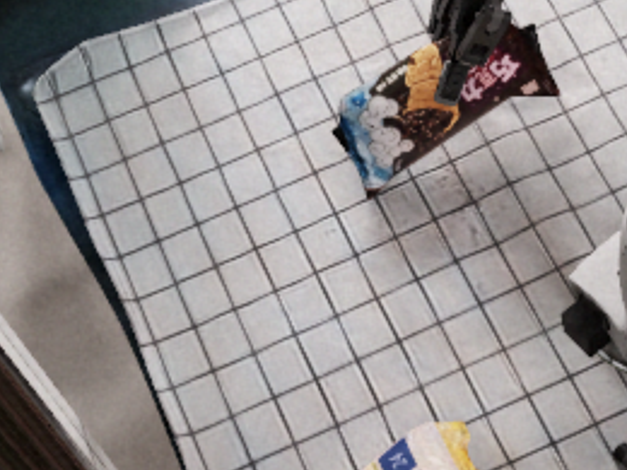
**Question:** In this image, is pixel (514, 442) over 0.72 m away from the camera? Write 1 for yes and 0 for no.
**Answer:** 1

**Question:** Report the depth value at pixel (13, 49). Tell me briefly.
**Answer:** Measured from the camera, pixel (13, 49) is 1.80 m away.

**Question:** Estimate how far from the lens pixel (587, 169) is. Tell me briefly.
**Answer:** The estimated depth of pixel (587, 169) from the camera is 1.61 m.

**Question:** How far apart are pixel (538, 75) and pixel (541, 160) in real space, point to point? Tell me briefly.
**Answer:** Taking depth into account, pixel (538, 75) and pixel (541, 160) are 0.07 m apart.

